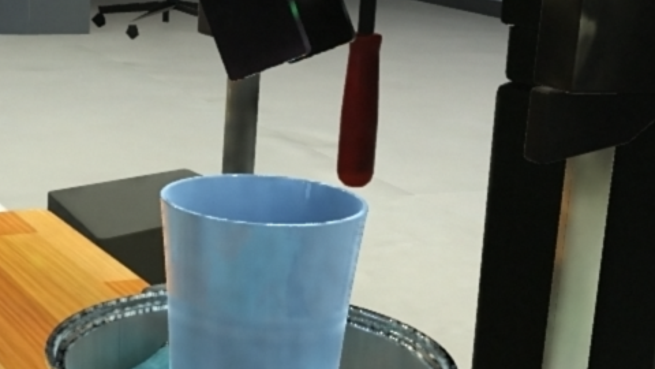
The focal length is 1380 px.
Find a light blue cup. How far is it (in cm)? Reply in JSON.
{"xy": [239, 338], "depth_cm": 31.3}
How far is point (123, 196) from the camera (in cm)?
205.7
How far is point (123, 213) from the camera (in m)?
1.957
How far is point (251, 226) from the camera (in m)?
0.305
